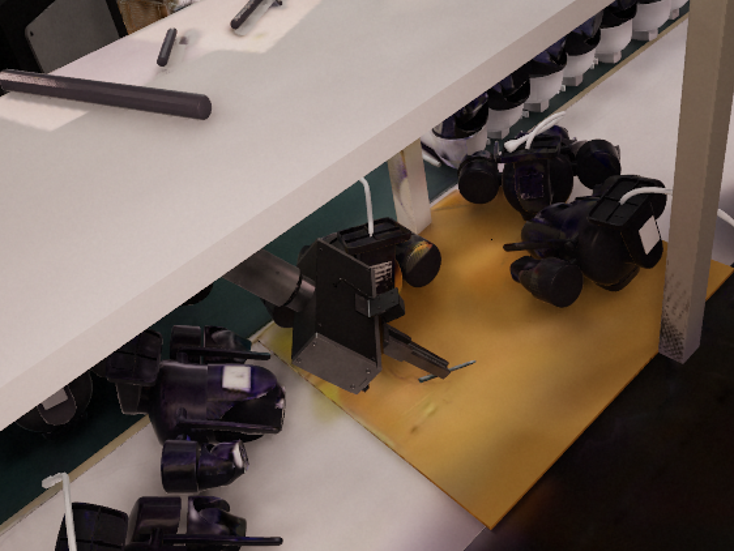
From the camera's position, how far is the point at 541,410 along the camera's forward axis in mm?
937

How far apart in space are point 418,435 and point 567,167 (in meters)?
0.443

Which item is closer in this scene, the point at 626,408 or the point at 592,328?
the point at 626,408

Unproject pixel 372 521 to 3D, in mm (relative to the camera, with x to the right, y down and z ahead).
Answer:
(6, 262, 871)

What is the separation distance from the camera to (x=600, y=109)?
1.407m

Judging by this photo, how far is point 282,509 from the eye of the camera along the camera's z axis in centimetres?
90.0

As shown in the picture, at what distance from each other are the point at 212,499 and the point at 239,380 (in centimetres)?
13.9

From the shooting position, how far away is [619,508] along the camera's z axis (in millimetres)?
839

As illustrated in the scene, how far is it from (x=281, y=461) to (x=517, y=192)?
1.599ft

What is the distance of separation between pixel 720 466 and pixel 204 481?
0.542m

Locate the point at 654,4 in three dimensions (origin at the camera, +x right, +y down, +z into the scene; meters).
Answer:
(0.528, -0.497, 1.490)

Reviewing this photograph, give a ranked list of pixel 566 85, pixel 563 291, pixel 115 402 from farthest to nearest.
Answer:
pixel 566 85
pixel 115 402
pixel 563 291

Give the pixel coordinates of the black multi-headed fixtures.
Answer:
(609, 251)

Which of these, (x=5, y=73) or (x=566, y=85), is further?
(x=566, y=85)

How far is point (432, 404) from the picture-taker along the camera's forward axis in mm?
970

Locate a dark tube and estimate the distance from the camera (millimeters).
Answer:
(120,94), 627 millimeters

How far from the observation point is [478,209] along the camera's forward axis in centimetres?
123.9

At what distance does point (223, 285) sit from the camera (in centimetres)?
121.1

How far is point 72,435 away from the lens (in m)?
1.032
